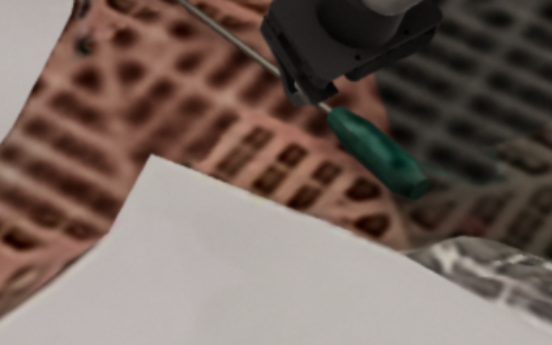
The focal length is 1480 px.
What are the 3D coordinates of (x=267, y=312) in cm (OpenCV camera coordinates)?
(-0.6, 9.6, 101.4)

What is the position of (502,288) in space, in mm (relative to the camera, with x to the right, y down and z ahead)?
(159, 81, 1038)

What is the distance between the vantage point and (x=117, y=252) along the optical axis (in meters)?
1.065

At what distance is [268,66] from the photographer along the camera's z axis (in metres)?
1.186

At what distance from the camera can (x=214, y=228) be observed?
1.070 m

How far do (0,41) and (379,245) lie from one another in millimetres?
377

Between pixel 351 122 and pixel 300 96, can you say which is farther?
pixel 351 122

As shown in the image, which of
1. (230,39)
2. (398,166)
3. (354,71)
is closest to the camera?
(354,71)

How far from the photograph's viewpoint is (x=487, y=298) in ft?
3.406

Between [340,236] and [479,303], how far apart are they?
0.114 m

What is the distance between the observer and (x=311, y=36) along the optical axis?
3.110 ft

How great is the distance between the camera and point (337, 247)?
1.064 meters

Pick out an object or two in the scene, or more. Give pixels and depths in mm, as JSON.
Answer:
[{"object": "green screwdriver", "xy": [351, 133], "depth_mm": 1120}]

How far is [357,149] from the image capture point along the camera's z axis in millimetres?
1116

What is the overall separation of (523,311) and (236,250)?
0.206 m

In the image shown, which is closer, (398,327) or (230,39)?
(398,327)

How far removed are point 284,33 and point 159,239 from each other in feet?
0.653

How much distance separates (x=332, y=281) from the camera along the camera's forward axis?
1.038 metres
